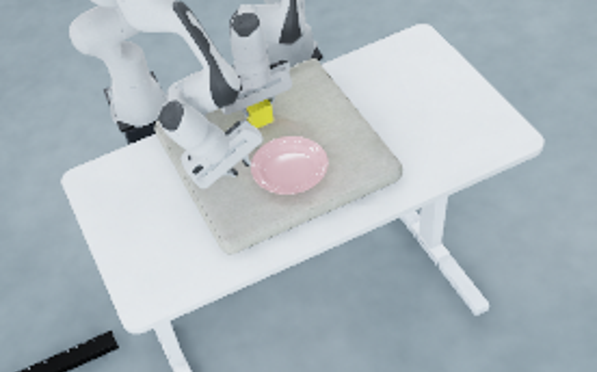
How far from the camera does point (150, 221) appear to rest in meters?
2.110

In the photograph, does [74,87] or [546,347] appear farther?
[74,87]

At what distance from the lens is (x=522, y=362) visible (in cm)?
256.4

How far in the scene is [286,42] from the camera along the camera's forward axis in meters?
2.079

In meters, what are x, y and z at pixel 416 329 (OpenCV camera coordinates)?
(0.388, 0.477, 2.663)

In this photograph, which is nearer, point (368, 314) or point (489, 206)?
point (368, 314)

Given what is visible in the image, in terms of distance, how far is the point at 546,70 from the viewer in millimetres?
3410

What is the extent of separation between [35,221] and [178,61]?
3.315 feet

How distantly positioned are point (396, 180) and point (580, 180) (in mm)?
1181

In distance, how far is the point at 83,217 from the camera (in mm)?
2136

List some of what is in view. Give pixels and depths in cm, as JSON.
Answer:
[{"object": "pink plate", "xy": [303, 156], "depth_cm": 214.5}]

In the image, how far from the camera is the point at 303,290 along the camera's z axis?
2.790 metres

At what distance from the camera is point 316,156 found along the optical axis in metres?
2.126

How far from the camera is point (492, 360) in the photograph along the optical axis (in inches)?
101.39

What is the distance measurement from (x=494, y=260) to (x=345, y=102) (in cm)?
91.4

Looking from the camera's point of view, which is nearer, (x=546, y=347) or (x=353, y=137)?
(x=353, y=137)

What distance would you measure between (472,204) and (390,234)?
0.323 meters

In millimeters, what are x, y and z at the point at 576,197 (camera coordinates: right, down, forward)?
(984, 49, 2977)
